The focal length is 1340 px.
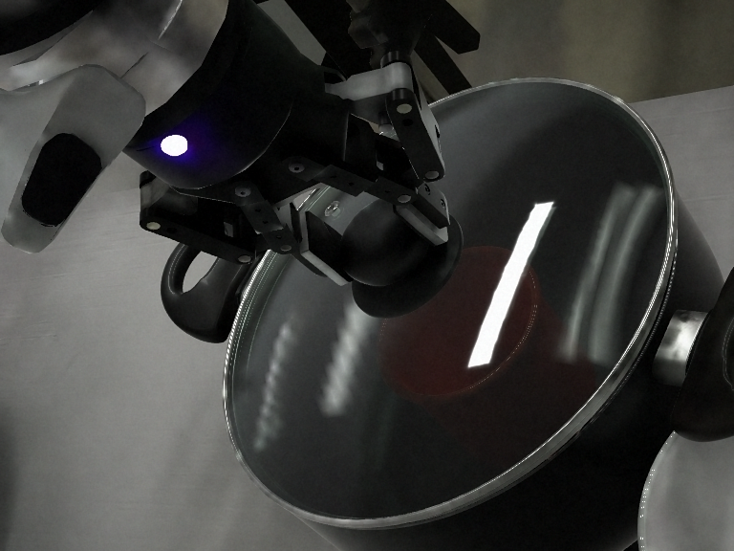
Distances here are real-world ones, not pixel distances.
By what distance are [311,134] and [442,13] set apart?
0.437 m

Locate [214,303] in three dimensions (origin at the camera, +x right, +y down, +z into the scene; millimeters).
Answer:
(-83, 15, 729)

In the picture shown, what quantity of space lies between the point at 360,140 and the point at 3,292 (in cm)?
59.2

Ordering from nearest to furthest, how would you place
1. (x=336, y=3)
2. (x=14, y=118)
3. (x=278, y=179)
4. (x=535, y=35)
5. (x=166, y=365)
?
(x=14, y=118), (x=278, y=179), (x=166, y=365), (x=336, y=3), (x=535, y=35)

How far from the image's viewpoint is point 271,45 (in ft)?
1.596

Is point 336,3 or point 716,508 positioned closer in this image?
point 716,508

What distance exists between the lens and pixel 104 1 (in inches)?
16.45

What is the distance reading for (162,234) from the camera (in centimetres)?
56.7

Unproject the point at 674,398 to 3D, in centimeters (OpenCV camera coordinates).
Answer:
(13.2, 5.3, 57.3)

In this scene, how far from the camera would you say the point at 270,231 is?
0.564 m

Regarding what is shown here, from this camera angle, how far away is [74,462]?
88.8cm

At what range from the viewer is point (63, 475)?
0.886 meters

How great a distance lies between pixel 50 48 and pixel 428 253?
0.227m

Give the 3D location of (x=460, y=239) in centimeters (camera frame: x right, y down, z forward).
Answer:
(4.2, -1.6, 60.2)

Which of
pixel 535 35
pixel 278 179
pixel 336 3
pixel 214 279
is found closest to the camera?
pixel 278 179

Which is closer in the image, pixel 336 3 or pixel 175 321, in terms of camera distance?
pixel 175 321

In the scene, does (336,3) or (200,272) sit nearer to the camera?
(200,272)

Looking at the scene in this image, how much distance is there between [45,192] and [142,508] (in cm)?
42.0

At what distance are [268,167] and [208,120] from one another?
67mm

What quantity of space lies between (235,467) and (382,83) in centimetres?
35.6

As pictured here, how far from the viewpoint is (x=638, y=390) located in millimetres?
555

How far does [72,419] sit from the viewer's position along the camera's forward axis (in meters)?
0.917

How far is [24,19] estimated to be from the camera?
1.337 feet
